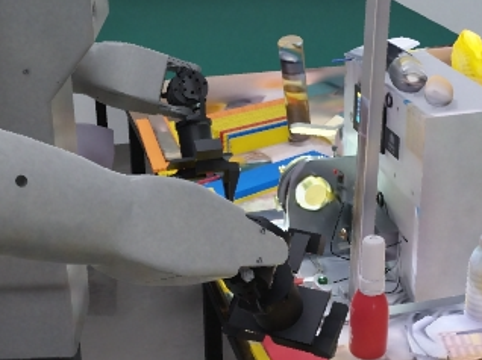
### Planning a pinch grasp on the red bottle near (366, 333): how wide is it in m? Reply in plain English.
0.06 meters, roughly.

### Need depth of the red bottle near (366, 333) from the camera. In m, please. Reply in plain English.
Looks like 1.40 meters.

